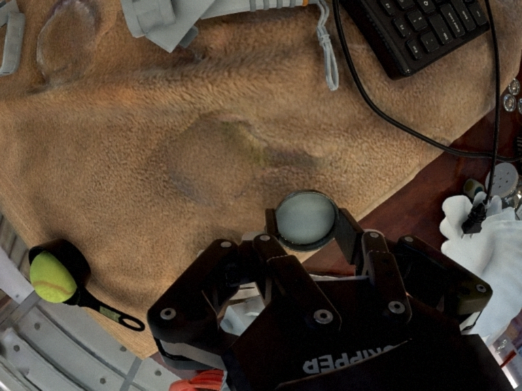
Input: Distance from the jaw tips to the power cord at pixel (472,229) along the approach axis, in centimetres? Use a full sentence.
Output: Projected onto the approach axis, the distance from the fingertips to the power cord at pixel (472,229) comes to 2.0 centimetres.
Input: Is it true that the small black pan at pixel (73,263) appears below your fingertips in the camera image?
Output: Yes.
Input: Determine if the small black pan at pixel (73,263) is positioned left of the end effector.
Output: Yes.
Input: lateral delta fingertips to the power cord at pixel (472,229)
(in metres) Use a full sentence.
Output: I need to move sideways to line up with the power cord at pixel (472,229), and the move is 0.183 metres right.
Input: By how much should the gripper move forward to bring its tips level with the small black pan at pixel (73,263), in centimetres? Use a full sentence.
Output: In the pointing direction, the distance still to close between the jaws and the small black pan at pixel (73,263) is 3.9 centimetres.
